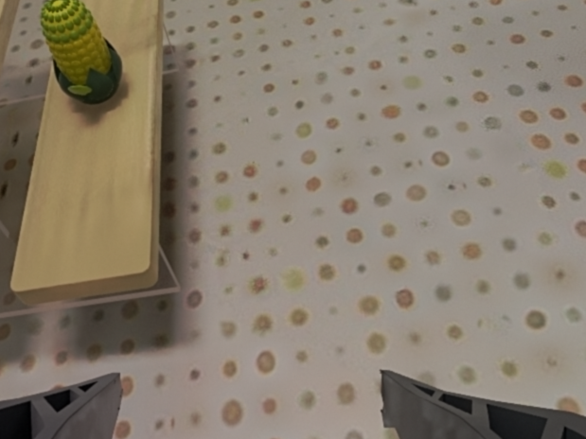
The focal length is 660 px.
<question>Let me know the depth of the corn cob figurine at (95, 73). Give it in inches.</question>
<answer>I'd say 10.6 in.</answer>
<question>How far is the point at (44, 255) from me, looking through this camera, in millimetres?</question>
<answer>I'd estimate 242 mm.</answer>
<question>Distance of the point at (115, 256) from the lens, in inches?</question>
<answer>Roughly 9.4 in from the viewpoint.</answer>
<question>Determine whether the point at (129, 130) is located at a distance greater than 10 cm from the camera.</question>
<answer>Yes.</answer>
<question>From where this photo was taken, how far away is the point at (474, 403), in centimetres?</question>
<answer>Roughly 10.2 cm.</answer>
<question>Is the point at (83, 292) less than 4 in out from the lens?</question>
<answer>No.</answer>
